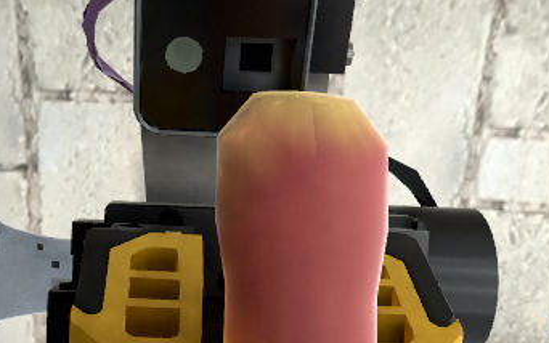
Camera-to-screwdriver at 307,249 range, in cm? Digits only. 11.6
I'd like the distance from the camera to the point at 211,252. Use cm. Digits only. 20.3
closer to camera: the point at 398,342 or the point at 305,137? point at 305,137
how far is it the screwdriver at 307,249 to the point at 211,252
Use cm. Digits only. 9.0
